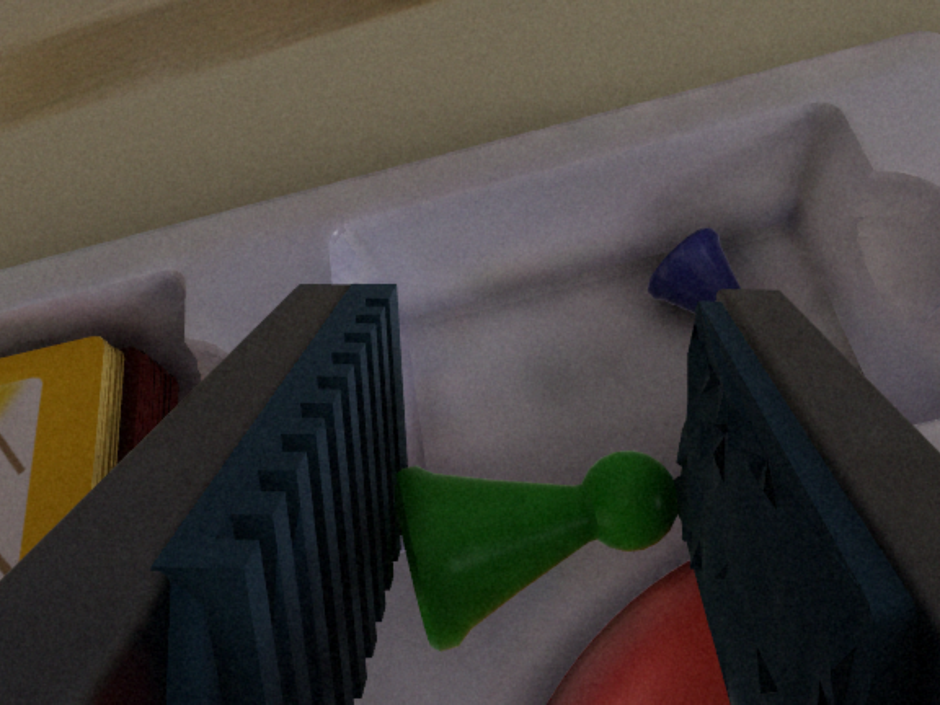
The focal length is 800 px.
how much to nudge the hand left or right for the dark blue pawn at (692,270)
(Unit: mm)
28 mm to the right.
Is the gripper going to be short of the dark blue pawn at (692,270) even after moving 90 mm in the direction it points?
No.
